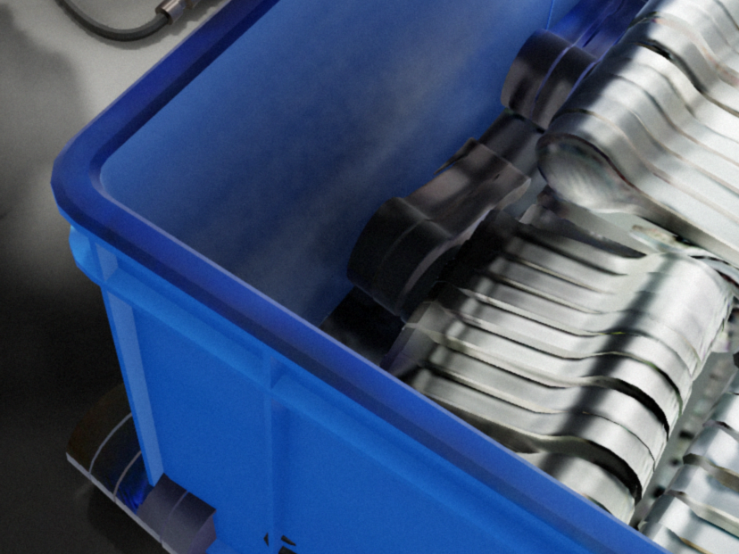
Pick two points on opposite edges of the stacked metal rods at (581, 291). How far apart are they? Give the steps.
Actual size ≈ 14.1 cm
Edge pixels: (469, 238), (710, 352)
Apparent size = √((710 - 469)² + (352 - 238)²) = 267 px
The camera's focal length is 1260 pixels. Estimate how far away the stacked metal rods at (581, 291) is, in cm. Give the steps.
Depth = focal length · actual size / apparent size = 1260 · 14.1 / 267 = 66.5 cm
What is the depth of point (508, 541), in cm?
41.5
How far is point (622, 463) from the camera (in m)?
0.59
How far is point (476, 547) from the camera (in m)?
0.46
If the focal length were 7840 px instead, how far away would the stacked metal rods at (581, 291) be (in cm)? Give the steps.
Depth = focal length · actual size / apparent size = 7840 · 14.1 / 267 = 414.0 cm
